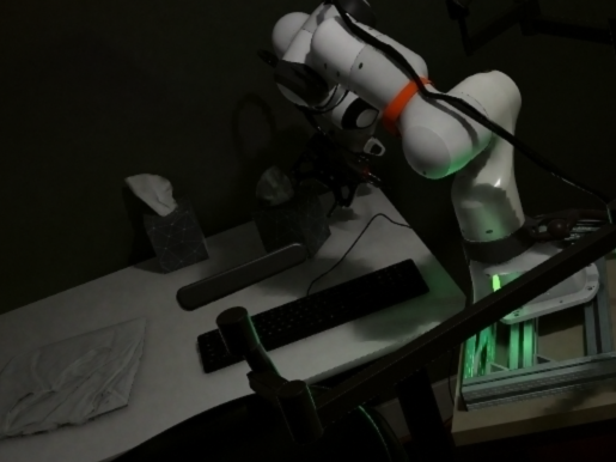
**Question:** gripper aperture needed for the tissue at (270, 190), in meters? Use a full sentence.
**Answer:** The breadth of the tissue at (270, 190) is about 0.07 meters.

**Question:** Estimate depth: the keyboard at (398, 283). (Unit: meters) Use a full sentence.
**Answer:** Along the camera's viewing axis, the keyboard at (398, 283) is 2.38 meters out.

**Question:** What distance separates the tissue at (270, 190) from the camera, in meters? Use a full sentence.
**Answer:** The tissue at (270, 190) lies at roughly 2.57 meters from the camera.

